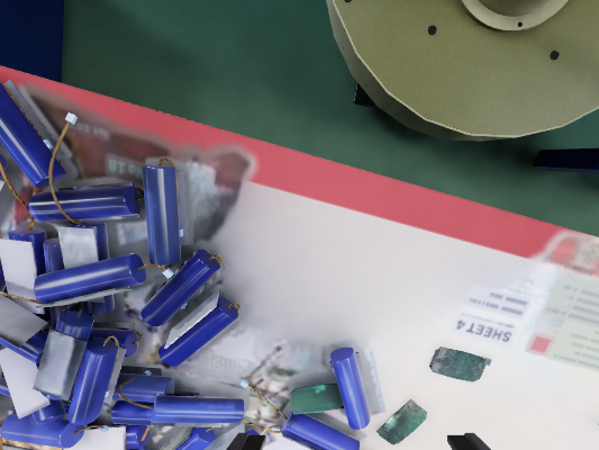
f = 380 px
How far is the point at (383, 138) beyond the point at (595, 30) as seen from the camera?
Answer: 15.6 inches
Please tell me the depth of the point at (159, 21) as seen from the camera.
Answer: 39.0 inches
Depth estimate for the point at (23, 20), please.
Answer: 35.5 inches
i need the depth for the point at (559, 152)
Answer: 33.3 inches
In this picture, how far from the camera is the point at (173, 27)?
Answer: 38.9 inches
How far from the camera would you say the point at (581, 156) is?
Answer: 29.9 inches
